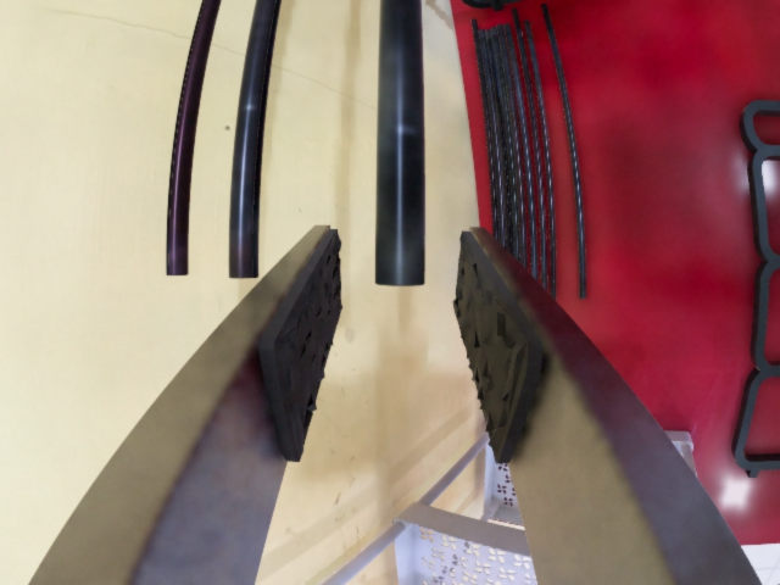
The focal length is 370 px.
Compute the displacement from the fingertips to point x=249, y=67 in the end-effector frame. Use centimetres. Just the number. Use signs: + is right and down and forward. [-5.4, -6.2, 4.7]
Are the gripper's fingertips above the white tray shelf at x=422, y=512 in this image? yes
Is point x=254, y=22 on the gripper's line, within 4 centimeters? no
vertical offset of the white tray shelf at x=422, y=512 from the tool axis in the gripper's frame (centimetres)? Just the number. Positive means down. 34.4
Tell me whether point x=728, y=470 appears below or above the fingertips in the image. below
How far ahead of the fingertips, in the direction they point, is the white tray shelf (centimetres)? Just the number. 13.9
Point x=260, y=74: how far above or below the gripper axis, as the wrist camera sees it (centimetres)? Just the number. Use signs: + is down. -5.8
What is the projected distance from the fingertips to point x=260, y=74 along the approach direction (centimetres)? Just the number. 4.6
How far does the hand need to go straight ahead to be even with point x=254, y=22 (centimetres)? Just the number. 5.5
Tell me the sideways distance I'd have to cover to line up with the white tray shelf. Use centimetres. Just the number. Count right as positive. 3.1
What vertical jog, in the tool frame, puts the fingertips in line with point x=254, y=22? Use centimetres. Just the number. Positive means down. -8.2
